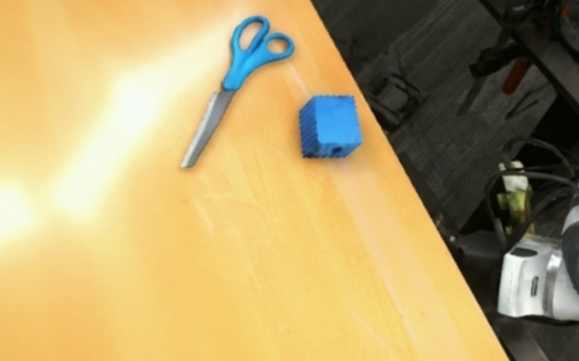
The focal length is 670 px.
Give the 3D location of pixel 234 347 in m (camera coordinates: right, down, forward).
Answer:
(-0.050, 0.150, 0.599)

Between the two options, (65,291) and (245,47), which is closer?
(65,291)

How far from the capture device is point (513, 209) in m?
0.793

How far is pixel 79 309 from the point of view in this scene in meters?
0.604

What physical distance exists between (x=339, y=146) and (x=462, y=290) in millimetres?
183

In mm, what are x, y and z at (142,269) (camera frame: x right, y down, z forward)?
(-140, 85, 628)

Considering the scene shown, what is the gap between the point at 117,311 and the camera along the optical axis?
60.6 centimetres

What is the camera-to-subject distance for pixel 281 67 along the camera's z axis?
76.7 centimetres

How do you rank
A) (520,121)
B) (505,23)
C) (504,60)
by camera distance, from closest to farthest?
(505,23)
(504,60)
(520,121)

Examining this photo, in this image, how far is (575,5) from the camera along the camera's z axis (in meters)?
1.010

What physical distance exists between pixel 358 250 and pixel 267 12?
32.4 cm

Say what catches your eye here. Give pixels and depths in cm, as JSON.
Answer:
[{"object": "blue-handled scissors", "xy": [221, 100], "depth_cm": 72.8}]

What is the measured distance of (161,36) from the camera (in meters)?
0.777

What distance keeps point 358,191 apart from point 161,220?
0.203 metres

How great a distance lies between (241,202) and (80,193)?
6.46 inches

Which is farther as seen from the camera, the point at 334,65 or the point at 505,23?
the point at 505,23

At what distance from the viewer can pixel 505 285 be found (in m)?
0.714

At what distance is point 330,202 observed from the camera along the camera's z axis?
682 mm
